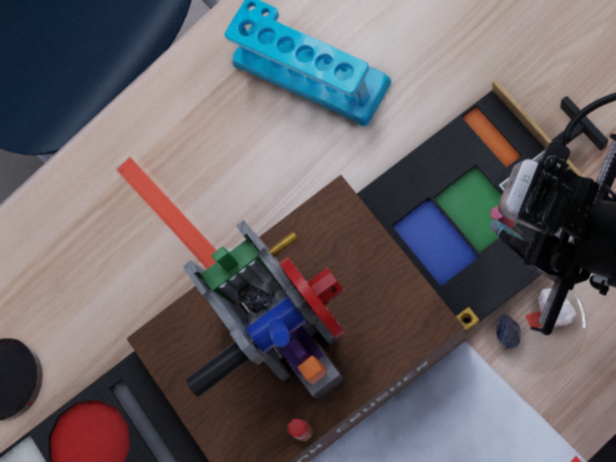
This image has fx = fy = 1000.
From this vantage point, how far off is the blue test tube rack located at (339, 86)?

96.4 centimetres

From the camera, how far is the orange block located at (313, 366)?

80.9 centimetres

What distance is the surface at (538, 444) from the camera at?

91.4 centimetres

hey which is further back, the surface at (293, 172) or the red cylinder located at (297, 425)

the surface at (293, 172)

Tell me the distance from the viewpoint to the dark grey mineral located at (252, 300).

83.8 centimetres

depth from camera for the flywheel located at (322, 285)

80.7 centimetres

